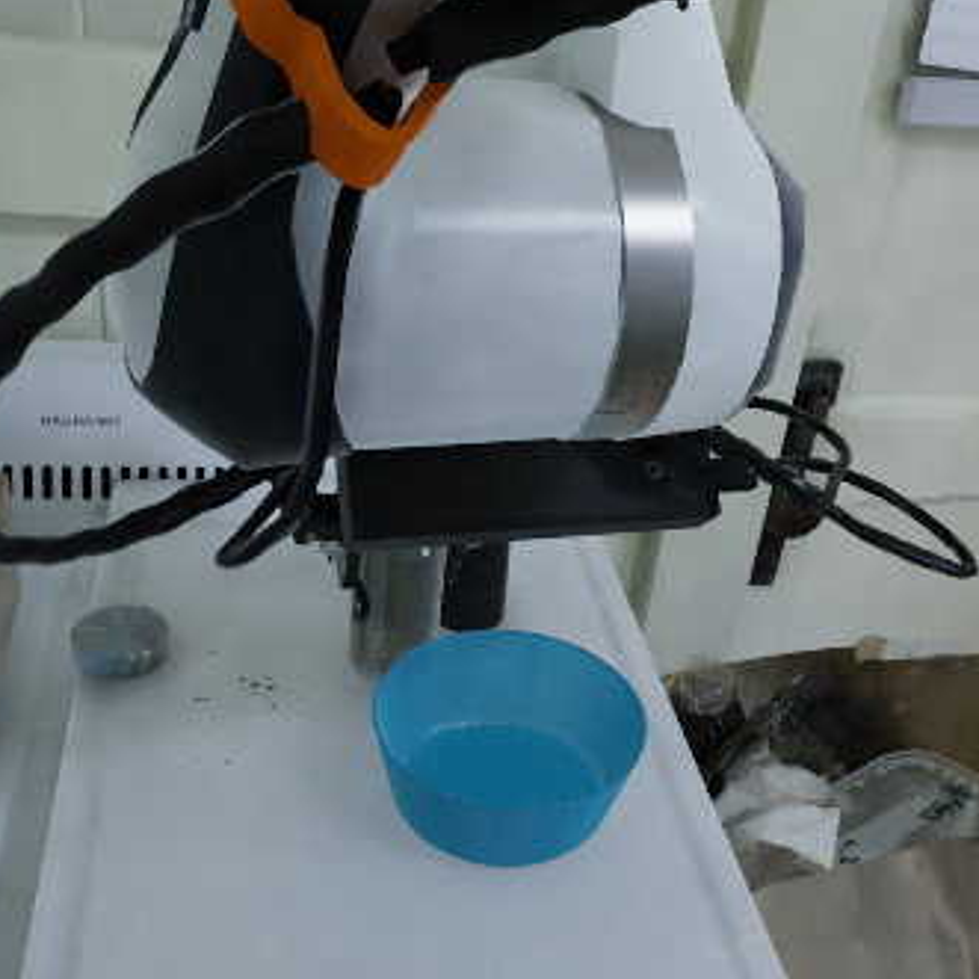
### between the white wrapper and the metal jar lid which is further from camera
the white wrapper

### Set the gripper width for the blue bowl: how wide is it?
11.7 centimeters

### Quick one: depth of the blue bowl?
59.5 centimeters

